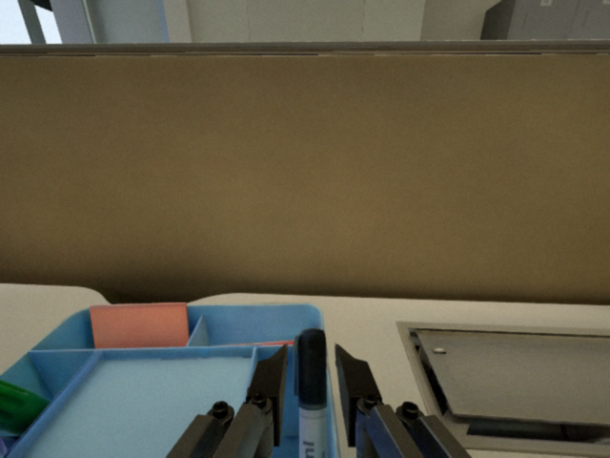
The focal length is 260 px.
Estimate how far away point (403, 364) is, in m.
0.279
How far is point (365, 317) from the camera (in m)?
0.345
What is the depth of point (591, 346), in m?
0.297
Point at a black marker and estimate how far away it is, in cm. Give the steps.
Position in the image: (313, 430)
Endpoints: (299, 432), (326, 432)
Size in the image = 326 - 299 = 27 px
Actual size ≈ 1.6 cm
Distance = focal length · actual size / size in the image = 260 · 1.6 / 27 = 15.4 cm
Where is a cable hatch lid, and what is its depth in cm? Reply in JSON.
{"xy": [477, 375], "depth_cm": 26.3}
